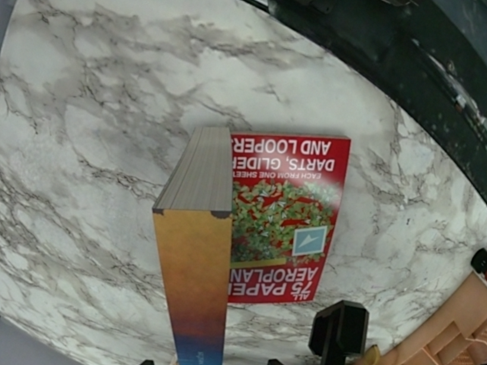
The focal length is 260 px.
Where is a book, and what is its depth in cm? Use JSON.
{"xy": [200, 211], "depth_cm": 8.6}
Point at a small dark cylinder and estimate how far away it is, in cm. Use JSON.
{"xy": [483, 263], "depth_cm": 23.7}
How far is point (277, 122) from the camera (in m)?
0.224
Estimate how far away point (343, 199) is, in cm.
24.7
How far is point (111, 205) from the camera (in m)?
0.273
